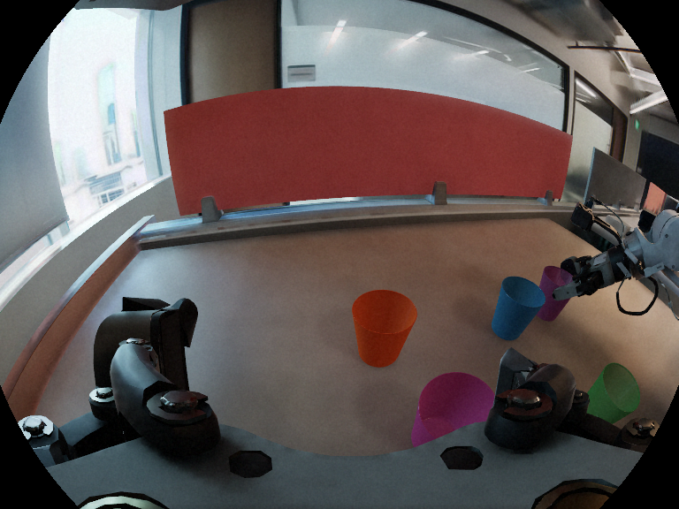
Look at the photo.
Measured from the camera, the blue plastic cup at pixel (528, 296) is 0.329 metres away.
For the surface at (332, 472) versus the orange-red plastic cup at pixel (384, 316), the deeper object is the orange-red plastic cup at pixel (384, 316).
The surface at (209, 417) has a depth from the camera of 0.023 metres.
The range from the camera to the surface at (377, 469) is 0.021 metres.
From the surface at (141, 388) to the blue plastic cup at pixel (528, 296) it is 0.460 metres.
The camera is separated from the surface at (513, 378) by 0.062 metres.
